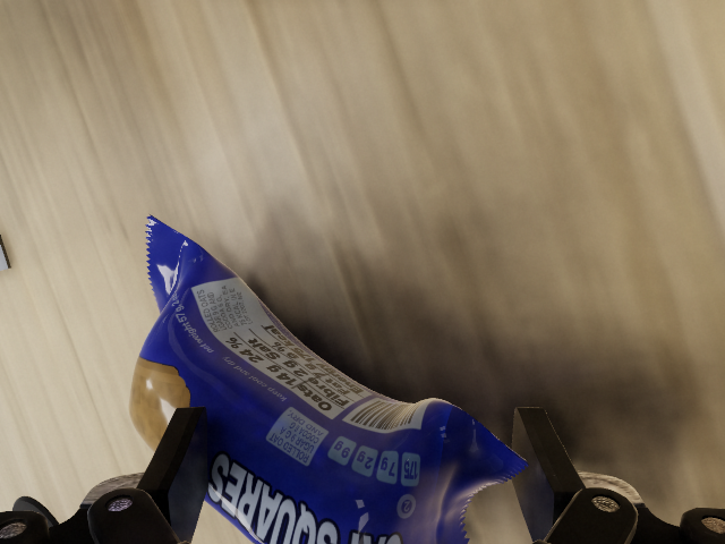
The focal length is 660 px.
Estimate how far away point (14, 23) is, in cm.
27.9
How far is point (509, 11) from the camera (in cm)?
14.9
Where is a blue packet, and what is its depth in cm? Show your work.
Position in the image: (281, 402)
Edges: (226, 519), (325, 361)
Apparent size = sqrt((325 - 226)^2 + (519 - 361)^2) = 186 px
Actual size: about 5.3 cm
Distance = focal length * actual size / apparent size = 660 * 5.3 / 186 = 18.8 cm
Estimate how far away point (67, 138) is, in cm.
27.7
